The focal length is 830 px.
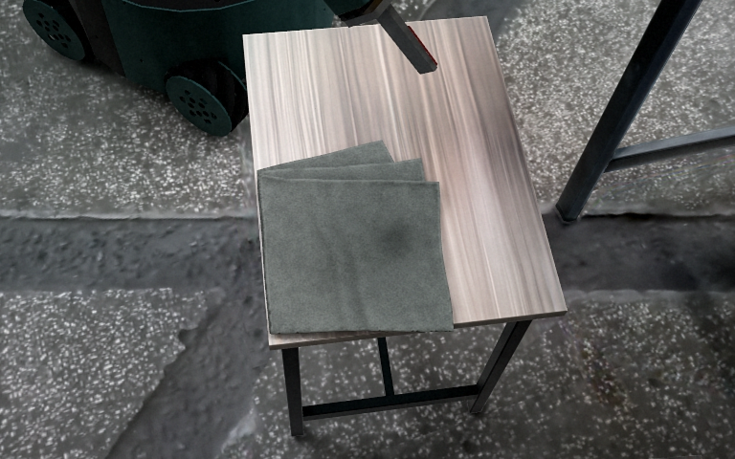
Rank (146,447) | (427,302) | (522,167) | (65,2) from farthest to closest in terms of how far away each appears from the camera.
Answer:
(65,2) > (146,447) > (522,167) > (427,302)

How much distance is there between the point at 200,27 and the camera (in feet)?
4.271

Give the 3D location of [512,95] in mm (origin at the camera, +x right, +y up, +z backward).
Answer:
(269, 250, -1544)

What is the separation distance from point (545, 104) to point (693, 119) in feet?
0.894

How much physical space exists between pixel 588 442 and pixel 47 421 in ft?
2.605

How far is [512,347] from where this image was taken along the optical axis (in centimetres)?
101.2

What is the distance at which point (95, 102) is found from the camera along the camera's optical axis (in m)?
1.495

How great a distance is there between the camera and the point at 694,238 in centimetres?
141.1

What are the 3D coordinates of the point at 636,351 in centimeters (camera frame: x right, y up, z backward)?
(42.3, -19.2, -130.4)

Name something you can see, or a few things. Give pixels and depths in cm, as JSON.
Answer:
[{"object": "light wooden stool", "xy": [432, 111], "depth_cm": 97.3}, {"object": "large metal-framed table", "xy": [604, 161], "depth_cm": 124.0}, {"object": "grey cloth", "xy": [333, 271], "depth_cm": 85.2}]

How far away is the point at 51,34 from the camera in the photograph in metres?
1.497

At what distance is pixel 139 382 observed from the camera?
1243 millimetres

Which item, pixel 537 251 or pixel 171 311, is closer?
pixel 537 251

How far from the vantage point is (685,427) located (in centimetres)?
124.7

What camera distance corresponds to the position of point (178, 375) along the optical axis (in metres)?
1.255

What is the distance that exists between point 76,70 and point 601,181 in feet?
3.188

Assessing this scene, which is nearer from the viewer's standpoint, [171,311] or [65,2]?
[171,311]

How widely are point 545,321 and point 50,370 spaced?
0.767 metres
